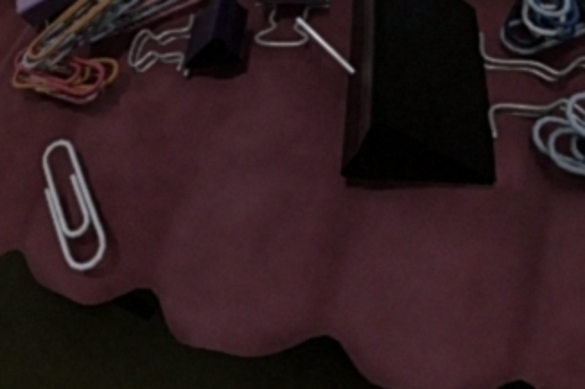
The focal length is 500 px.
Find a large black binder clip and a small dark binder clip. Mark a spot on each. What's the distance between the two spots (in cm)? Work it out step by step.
Large black binder clip: pixel (440, 94), depth ≈ 7.1 cm
Small dark binder clip: pixel (225, 29), depth ≈ 8.9 cm
Offset across the image ≈ 3.7 cm
Depth offset = 8.9 − 7.1 = 1.8 cm
Straight-line distance = √(offset across the image² + depth offset²) = √(3.7² + 1.8²) = 4.1 cm
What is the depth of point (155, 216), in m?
0.087
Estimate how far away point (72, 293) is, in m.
0.085
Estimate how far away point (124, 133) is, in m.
0.094
